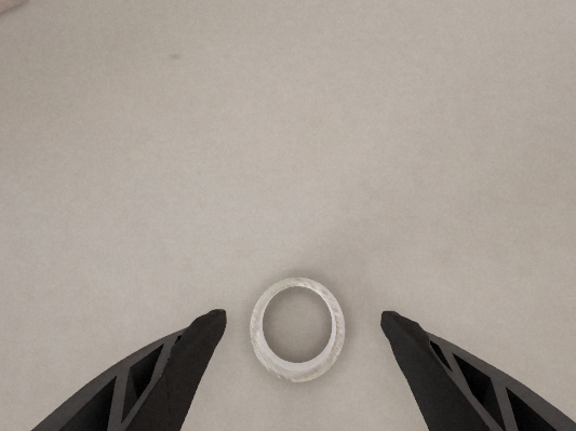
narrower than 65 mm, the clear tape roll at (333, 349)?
Yes

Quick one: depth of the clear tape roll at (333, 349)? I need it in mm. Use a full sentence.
The z-distance from the camera to the clear tape roll at (333, 349) is 105 mm.

